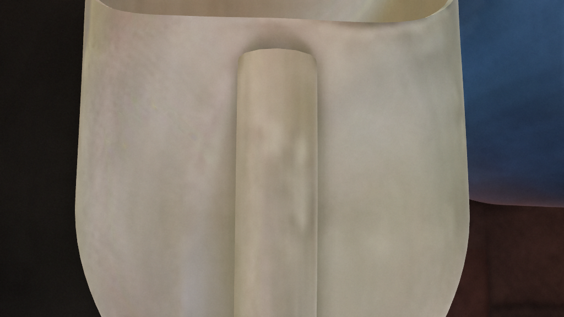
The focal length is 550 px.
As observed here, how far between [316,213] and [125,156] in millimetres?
63

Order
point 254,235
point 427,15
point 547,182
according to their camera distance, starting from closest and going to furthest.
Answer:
point 254,235 < point 427,15 < point 547,182

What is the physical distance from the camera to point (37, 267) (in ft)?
0.842

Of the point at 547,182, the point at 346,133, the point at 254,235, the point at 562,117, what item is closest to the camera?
the point at 254,235

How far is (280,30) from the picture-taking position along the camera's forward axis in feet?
0.491

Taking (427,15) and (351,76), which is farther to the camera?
(427,15)

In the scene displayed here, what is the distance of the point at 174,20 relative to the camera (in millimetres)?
154

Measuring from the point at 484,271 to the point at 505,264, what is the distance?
0.085 feet

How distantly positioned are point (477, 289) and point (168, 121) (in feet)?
1.642

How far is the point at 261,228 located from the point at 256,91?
36mm

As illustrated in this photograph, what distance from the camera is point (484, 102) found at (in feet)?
1.260

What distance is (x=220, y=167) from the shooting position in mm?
169

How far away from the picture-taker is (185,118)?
16.4 cm

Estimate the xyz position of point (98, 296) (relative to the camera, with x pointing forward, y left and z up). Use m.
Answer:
(0.177, 0.059, -0.044)

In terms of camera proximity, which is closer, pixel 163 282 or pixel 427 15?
pixel 163 282

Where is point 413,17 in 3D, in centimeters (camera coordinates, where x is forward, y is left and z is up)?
(25.4, -6.1, 6.5)

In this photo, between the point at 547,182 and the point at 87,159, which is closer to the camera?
the point at 87,159

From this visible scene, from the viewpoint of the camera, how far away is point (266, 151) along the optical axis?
0.143 m

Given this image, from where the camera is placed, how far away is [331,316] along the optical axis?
175 millimetres

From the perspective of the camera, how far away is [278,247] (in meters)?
0.140

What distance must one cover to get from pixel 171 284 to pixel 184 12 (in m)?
0.158

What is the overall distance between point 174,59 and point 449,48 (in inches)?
3.40

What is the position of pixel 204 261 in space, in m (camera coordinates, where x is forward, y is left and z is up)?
(0.173, 0.024, -0.032)
